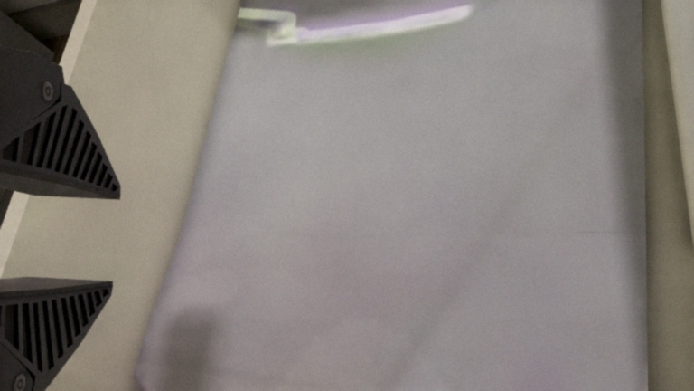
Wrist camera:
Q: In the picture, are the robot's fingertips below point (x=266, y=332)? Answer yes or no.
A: No
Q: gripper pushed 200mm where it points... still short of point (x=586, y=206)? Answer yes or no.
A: No
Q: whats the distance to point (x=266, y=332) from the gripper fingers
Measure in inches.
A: ~5.2in
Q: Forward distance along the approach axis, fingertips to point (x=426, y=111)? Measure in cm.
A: ~14.8cm
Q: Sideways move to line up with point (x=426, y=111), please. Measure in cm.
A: 12.1cm right
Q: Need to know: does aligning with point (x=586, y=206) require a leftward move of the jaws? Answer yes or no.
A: No
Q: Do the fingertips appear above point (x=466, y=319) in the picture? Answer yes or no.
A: Yes
